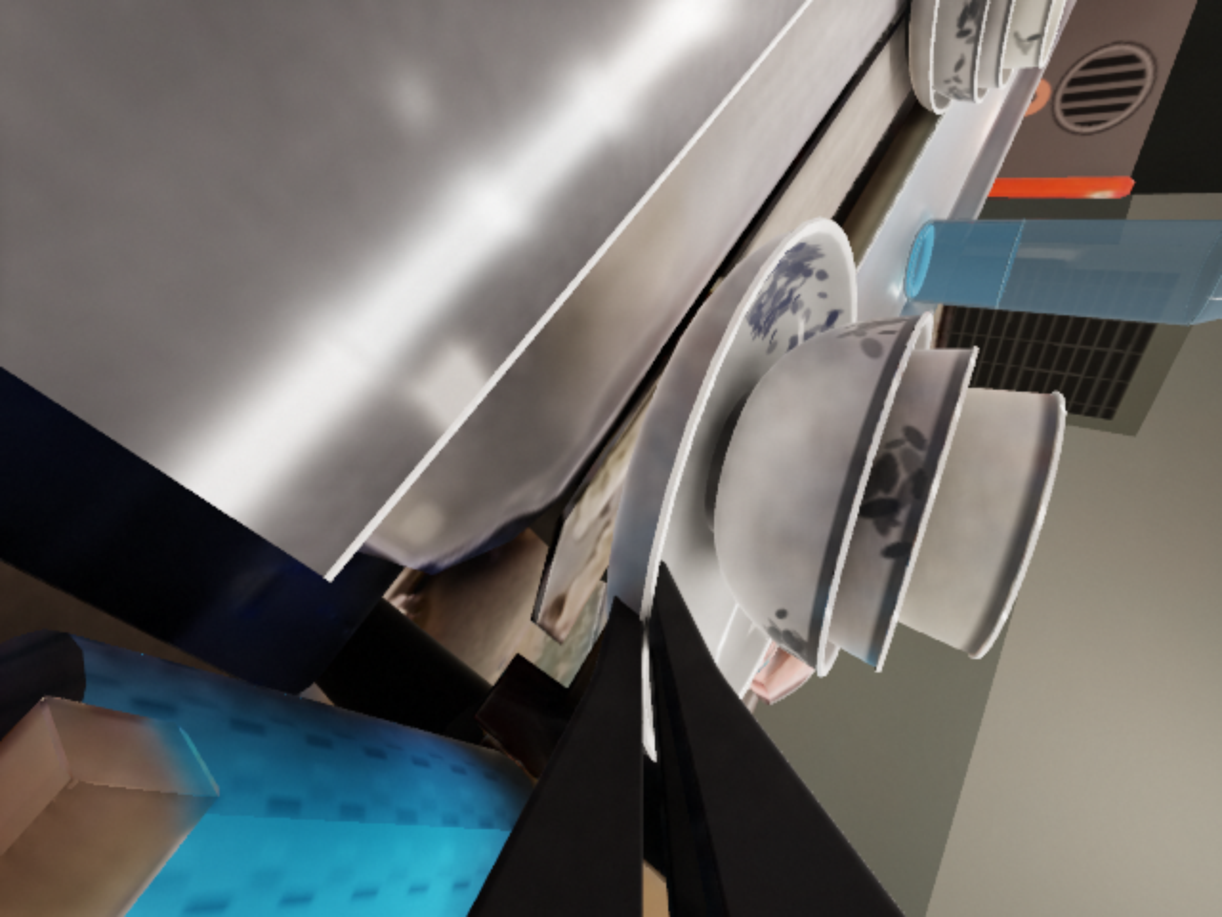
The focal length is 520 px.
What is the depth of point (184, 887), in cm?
10.6
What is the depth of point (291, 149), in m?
0.071
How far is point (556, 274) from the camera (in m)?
0.121
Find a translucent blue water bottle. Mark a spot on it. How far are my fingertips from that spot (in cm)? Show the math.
Where the fingertips would meet: pixel (642, 581), depth ≈ 11.5 cm
Translucent blue water bottle: pixel (944, 256), depth ≈ 42.6 cm
Forward = object depth - fingertip depth = 42.6 - 11.5 = 31.1 cm
Right of the fingertips ≈ 26.8 cm
Down from the fingertips ≈ -19.4 cm
Total distance = sqrt(forward^2 + right^2 + down^2) = sqrt(31.1^2 + 26.8^2 + (-19.4)^2) = 45.4 cm
